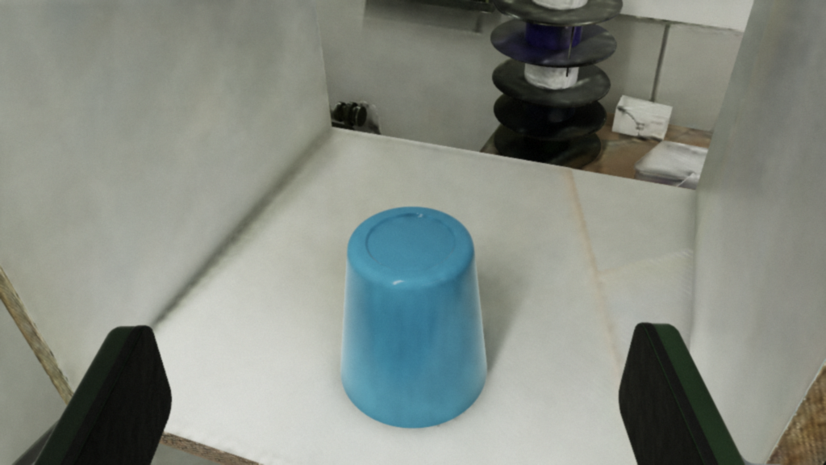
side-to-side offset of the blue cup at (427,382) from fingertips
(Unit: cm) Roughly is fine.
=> That's 1 centimeter to the right.
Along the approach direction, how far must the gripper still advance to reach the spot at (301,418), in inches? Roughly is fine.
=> 4 inches from the fingertips.
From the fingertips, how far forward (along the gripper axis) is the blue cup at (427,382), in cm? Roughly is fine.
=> Around 11 centimeters forward.
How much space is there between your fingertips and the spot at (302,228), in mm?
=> 312 millimeters.
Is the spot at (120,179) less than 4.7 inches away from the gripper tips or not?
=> No
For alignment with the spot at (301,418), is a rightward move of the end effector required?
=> No
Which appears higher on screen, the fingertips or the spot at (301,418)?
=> The fingertips are higher in the image.
